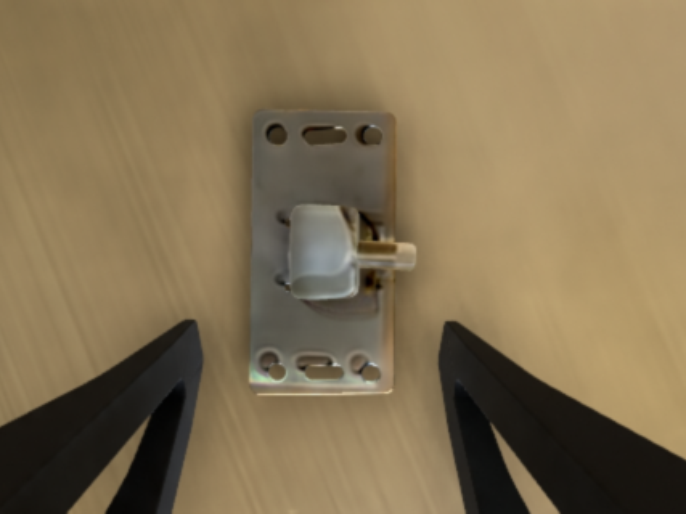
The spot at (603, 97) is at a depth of 13.1 centimetres.
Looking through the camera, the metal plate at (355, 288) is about 11.4 centimetres away.
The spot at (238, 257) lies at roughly 12.8 centimetres from the camera.
